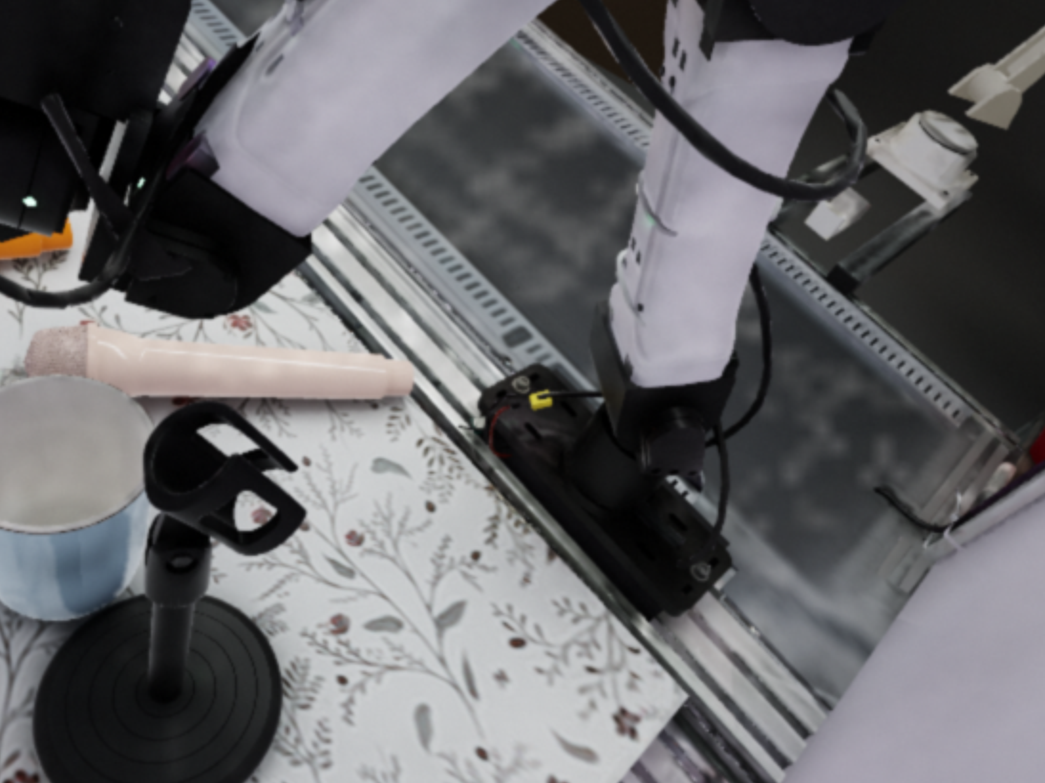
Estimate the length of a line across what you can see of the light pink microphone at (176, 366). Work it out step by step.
Physical size ≈ 23.3 cm
Edges: (27, 350), (410, 393)
Size in the image = √((410 - 27)² + (393 - 350)²) = 385 px
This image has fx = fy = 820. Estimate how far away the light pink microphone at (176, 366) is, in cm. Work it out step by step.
Distance = focal length × physical size / size in the image = 820 × 23.3 / 385 = 49.6 cm
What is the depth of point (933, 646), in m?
0.495
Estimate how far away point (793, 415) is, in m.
0.726
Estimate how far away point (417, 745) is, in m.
0.441
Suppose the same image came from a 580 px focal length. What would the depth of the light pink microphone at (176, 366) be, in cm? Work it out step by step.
Distance = focal length × physical size / size in the image = 580 × 23.3 / 385 = 35.1 cm
